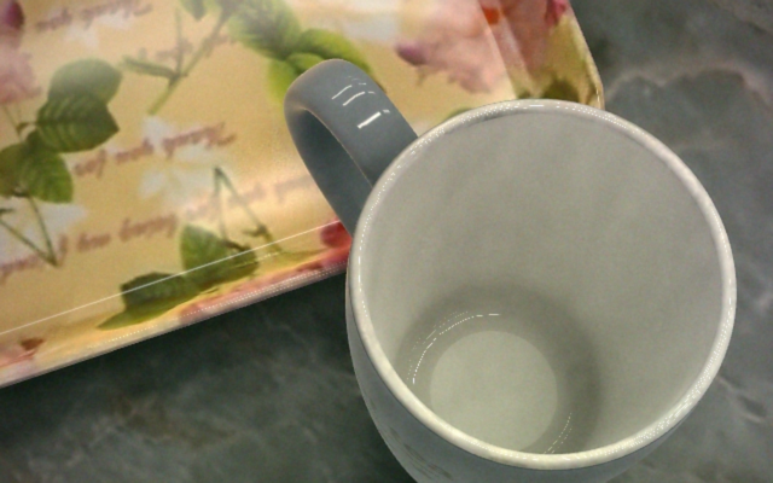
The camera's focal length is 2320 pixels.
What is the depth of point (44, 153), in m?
0.501
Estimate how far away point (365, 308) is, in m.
0.407
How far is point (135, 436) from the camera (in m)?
0.487
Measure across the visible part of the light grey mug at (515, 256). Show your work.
True span ≈ 6.9 cm
Opposite edges: (345, 304), (713, 202)
Apparent span = sqrt((713 - 345)^2 + (304 - 202)^2) = 382 px
